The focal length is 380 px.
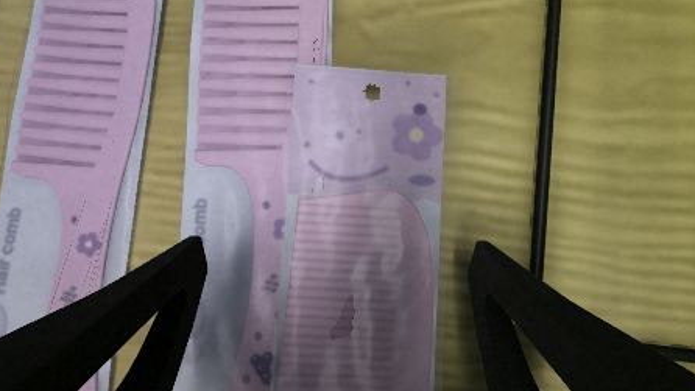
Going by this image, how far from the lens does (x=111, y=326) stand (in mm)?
72

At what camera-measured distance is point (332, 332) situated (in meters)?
0.139

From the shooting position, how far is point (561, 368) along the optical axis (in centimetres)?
6.8

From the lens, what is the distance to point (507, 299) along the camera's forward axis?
8.9 cm

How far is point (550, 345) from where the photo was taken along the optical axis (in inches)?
2.82

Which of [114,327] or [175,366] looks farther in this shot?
[175,366]

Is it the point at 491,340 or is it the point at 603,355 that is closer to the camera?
the point at 603,355

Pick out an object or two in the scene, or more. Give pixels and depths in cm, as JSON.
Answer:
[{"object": "pink comb", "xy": [379, 265], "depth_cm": 13.9}]

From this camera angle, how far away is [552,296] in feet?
0.255

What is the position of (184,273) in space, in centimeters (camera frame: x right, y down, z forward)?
(-4.2, 2.0, 10.0)

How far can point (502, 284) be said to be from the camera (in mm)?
91

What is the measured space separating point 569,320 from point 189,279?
90 millimetres

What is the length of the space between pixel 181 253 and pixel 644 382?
95 mm

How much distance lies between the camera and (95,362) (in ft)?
0.225

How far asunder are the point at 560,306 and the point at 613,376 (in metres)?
0.019

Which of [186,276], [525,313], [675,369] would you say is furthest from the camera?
[186,276]

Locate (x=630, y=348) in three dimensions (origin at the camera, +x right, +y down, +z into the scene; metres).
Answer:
(0.046, 0.025, 0.062)

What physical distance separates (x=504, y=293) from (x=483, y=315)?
0.57 inches
